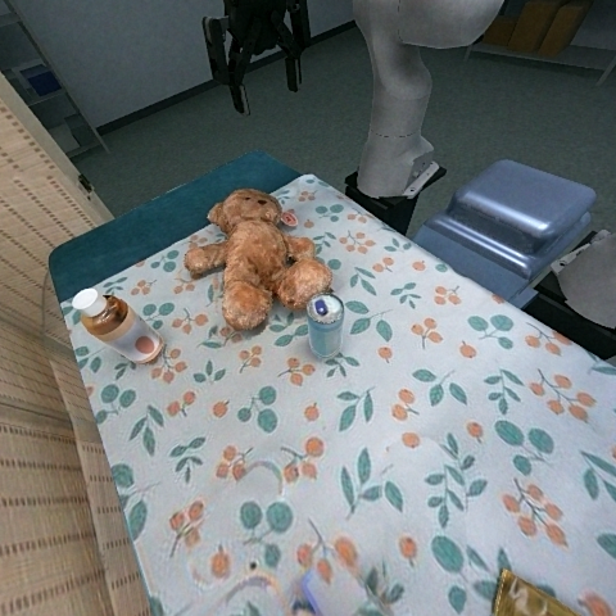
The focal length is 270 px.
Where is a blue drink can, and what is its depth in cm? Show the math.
Location: (325, 313)
Endpoints: (308, 325), (343, 325)
Apparent size = 343 - 308 = 35 px
Physical size ≈ 5.3 cm
Depth = focal length × physical size / apparent size = 270 × 5.3 / 35 = 40.9 cm
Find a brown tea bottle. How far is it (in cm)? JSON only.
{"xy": [125, 330], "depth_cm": 43.9}
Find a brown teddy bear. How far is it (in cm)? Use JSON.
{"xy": [257, 262], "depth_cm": 54.3}
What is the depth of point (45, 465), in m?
0.521
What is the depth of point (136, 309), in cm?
60.3
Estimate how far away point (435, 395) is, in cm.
43.5
